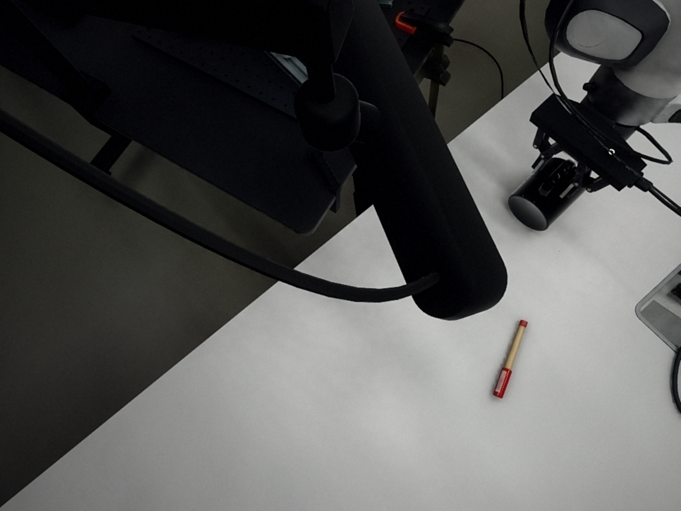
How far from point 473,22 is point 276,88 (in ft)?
4.554

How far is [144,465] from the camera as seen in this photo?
2.435 feet

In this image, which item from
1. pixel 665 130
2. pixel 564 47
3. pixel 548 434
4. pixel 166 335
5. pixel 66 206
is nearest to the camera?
pixel 564 47

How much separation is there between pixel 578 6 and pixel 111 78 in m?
0.759

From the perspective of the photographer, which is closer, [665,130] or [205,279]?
[665,130]

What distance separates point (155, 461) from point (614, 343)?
0.768 metres

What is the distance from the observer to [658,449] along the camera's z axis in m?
0.681

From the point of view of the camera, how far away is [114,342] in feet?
5.156

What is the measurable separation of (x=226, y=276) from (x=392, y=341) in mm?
975

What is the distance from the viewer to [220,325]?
5.098 feet

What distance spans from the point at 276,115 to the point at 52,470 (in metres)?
0.699

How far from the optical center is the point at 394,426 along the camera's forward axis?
0.725 metres

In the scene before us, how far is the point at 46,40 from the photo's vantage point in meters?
0.693

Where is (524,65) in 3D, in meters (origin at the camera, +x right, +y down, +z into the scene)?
(0.704, -0.727, 1.741)

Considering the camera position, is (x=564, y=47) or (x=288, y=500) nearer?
(x=564, y=47)

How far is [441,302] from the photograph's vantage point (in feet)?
0.558

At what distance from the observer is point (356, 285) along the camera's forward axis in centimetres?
79.7

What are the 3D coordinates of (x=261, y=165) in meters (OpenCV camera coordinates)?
(-0.129, -0.148, 0.747)

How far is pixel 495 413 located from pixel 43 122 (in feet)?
6.668

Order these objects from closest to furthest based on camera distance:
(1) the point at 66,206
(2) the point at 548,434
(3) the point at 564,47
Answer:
1. (3) the point at 564,47
2. (2) the point at 548,434
3. (1) the point at 66,206

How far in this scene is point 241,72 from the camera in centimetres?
79.0

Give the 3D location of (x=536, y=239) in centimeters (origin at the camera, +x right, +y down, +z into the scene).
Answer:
(34.1, -2.8, 79.1)

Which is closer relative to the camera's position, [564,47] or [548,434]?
[564,47]
